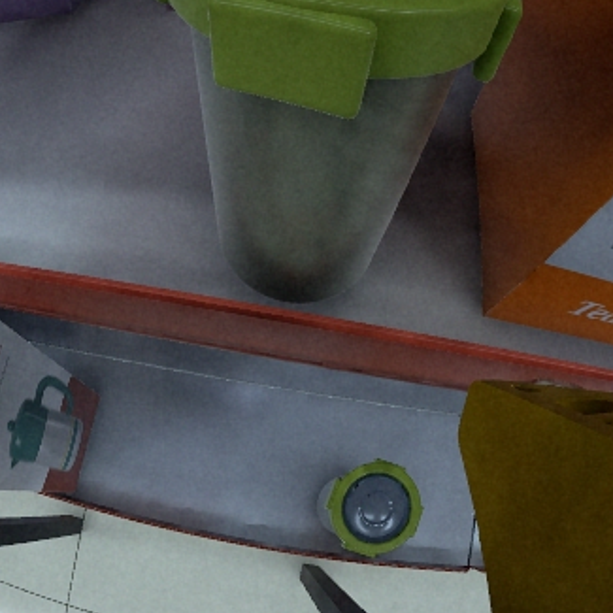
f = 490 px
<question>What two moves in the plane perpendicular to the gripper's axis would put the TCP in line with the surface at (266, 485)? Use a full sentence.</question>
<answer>It's 32 mm right and 306 mm down in the gripper's frame.</answer>
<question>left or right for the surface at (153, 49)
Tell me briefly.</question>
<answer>It's left for the surface at (153, 49).</answer>
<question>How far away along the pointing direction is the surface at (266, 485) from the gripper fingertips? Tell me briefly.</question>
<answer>The surface at (266, 485) is 278 mm ahead.</answer>
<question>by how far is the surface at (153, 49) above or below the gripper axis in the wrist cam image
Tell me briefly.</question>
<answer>The surface at (153, 49) is 80 mm up.</answer>
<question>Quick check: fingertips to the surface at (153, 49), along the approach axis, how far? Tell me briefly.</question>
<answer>About 203 mm.</answer>
